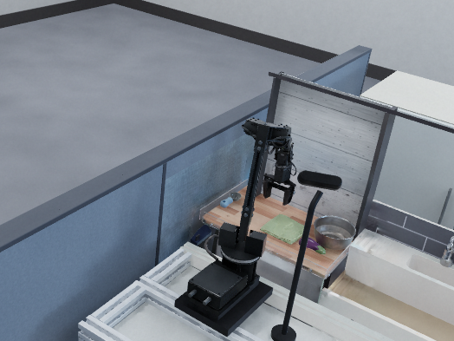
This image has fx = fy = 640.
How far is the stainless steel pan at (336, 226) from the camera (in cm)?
181.3
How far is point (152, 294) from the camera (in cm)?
153.3
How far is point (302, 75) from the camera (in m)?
2.309
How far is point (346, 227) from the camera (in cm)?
179.8
